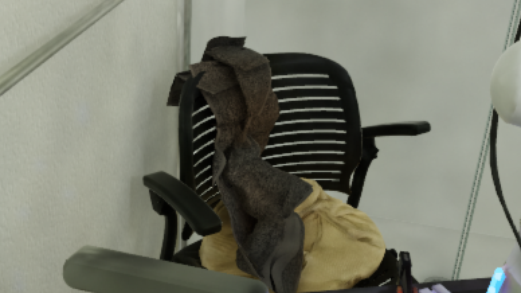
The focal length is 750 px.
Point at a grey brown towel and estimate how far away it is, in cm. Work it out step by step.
Pixel: (224, 59)
Edge pixels: (204, 51), (300, 272)
Span in the image = sqrt((300 - 204)**2 + (272 - 51)**2) = 241 px
Physical span ~ 50.9 cm
Distance = focal length * physical span / span in the image = 750 * 50.9 / 241 = 158.4 cm
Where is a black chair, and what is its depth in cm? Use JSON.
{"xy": [360, 151], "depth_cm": 173.2}
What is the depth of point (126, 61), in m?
1.468
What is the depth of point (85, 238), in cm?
139.0
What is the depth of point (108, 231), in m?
1.508
